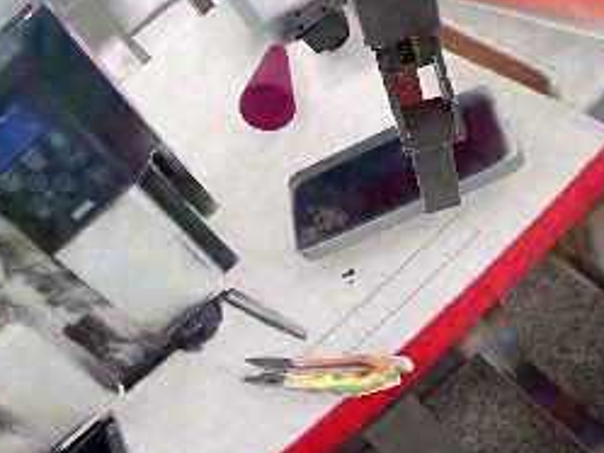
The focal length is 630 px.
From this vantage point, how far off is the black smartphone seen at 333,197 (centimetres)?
Around 43.4 cm.

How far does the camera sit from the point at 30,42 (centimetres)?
Around 31.4 cm.

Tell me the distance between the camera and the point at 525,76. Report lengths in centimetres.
Around 44.2 cm.

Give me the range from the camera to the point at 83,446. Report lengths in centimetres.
Around 44.6 cm.

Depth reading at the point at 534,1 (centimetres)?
Around 42.5 cm.

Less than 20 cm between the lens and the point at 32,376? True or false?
False.

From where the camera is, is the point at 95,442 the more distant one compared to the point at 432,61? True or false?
True.

